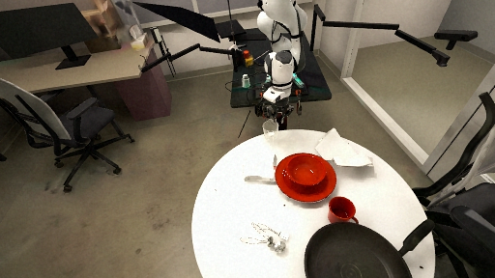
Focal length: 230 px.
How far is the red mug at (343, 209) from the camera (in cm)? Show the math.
Actual size ≈ 10.8 cm
Opposite edges: (328, 209), (355, 210)
Apparent size = √((355 − 328)² + (210 − 209)²) = 27 px
Depth = focal length × actual size ÷ apparent size = 230 × 10.8 ÷ 27 = 92.0 cm
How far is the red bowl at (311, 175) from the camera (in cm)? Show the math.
Actual size ≈ 16.6 cm
Opposite edges: (286, 170), (325, 170)
Apparent size = 325 − 286 = 39 px
Depth = focal length × actual size ÷ apparent size = 230 × 16.6 ÷ 39 = 97.9 cm
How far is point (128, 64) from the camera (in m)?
2.069
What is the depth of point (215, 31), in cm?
199.0
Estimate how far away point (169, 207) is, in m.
1.842
